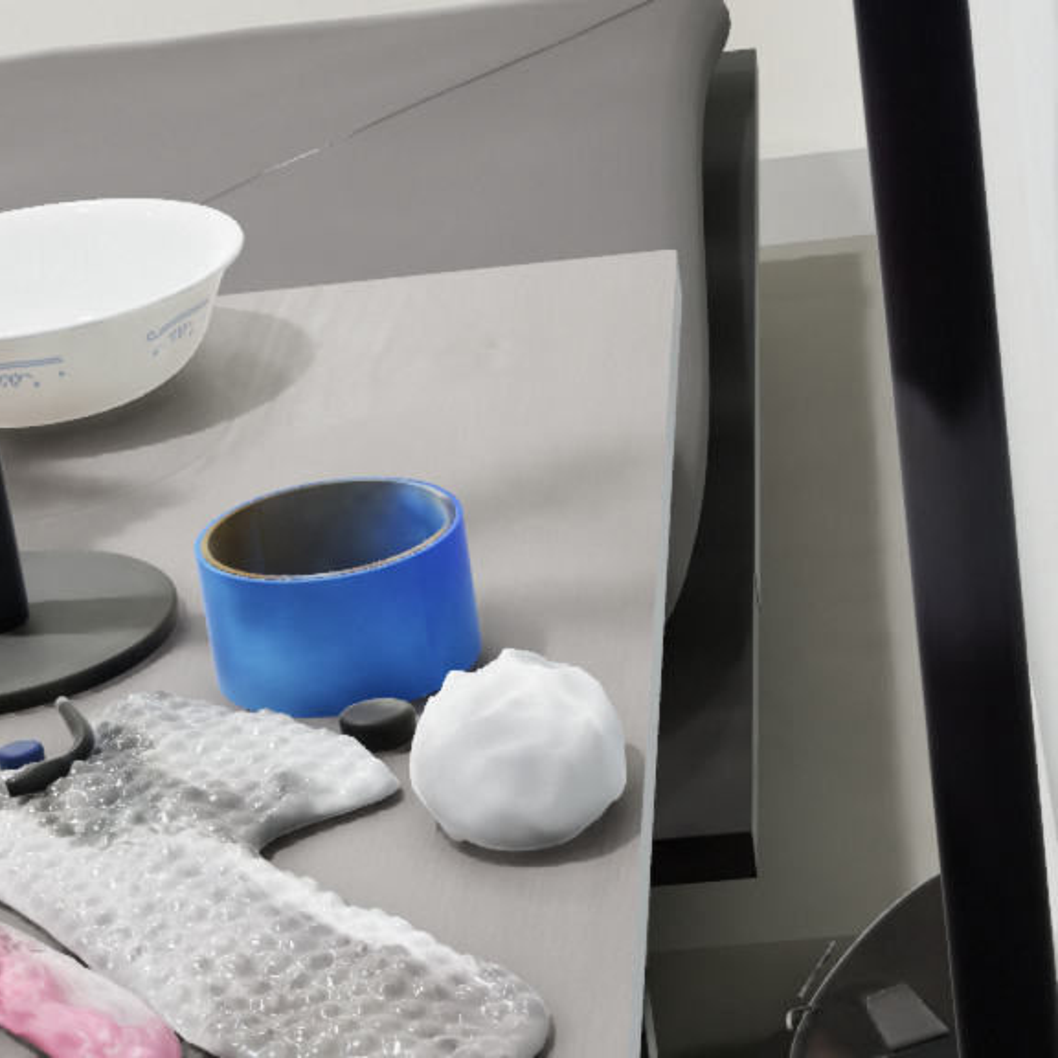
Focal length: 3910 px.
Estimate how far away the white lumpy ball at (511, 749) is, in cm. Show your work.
Actual span ≈ 5.7 cm
Edge pixels: (411, 749), (624, 749)
Span in pixels = 624 - 411 = 213 px
Distance = focal length * actual span / span in pixels = 3910 * 5.7 / 213 = 104.6 cm
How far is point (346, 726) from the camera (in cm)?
110.2
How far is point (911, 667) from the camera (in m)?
2.880
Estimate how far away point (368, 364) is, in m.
1.414
